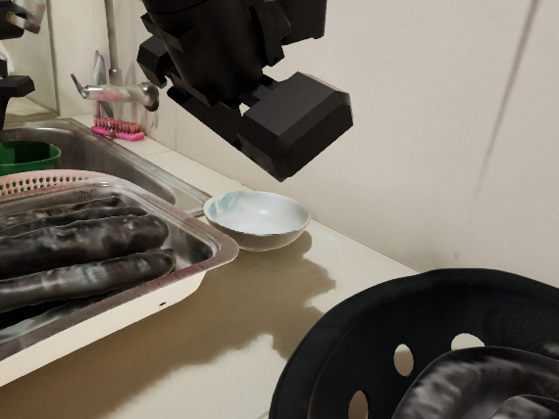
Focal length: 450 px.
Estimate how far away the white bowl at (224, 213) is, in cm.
56.0
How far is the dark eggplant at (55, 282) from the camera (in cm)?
39.0
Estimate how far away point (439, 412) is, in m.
0.257
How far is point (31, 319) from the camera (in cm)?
36.2
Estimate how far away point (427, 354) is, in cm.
32.5
